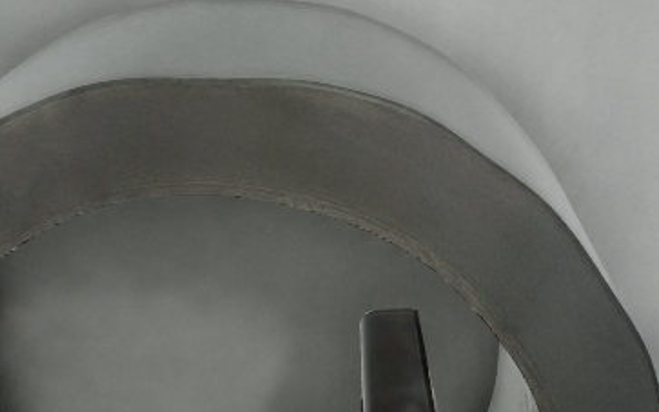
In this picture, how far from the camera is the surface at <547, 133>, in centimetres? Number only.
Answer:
19
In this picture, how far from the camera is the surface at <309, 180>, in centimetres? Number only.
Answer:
14
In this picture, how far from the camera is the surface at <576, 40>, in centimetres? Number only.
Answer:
18
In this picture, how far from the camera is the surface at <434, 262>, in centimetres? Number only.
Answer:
14
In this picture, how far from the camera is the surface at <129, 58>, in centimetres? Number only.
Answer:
14
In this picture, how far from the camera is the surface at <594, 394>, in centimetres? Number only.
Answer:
14
